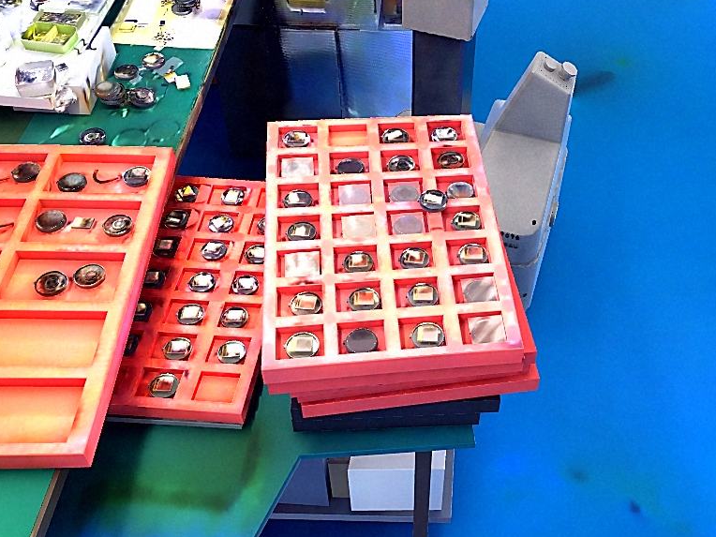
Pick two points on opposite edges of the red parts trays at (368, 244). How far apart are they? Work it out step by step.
True size ≈ 34.8 cm
Opposite edges: (264, 253), (499, 233)
Size in pixels = √((499 - 264)² + (253 - 233)²) = 236 px
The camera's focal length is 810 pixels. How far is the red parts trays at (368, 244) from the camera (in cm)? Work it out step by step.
Distance = focal length × true size / size in pixels = 810 × 34.8 / 236 = 119.4 cm
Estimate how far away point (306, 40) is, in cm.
222.4
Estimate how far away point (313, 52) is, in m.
2.254
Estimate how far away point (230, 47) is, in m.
2.225
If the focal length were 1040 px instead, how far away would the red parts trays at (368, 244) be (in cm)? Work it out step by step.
Distance = focal length × true size / size in pixels = 1040 × 34.8 / 236 = 153.4 cm
